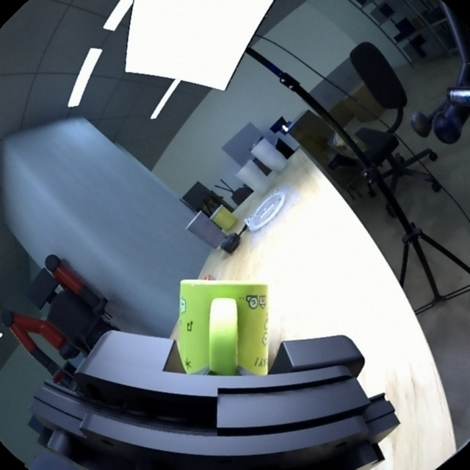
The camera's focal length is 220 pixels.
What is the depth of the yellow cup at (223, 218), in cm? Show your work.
Actual size ≈ 8.9 cm
Endpoints: (215, 211), (232, 226)
Size in pixels = √((232 − 215)² + (226 − 211)²) = 23 px
Distance from the camera = focal length × actual size ÷ size in pixels = 220 × 8.9 ÷ 23 = 85.1 cm
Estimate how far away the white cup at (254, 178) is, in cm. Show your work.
Actual size ≈ 12.7 cm
Endpoints: (242, 166), (266, 190)
Size in pixels = √((266 − 242)² + (190 − 166)²) = 34 px
Distance from the camera = focal length × actual size ÷ size in pixels = 220 × 12.7 ÷ 34 = 82.2 cm
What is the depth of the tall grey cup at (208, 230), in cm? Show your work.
Actual size ≈ 7.2 cm
Endpoints: (201, 240), (214, 223)
Size in pixels = √((214 − 201)² + (240 − 223)²) = 21 px
Distance from the camera = focal length × actual size ÷ size in pixels = 220 × 7.2 ÷ 21 = 75.4 cm
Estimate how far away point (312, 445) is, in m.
0.020
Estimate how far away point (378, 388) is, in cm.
9.4
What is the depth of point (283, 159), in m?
0.837
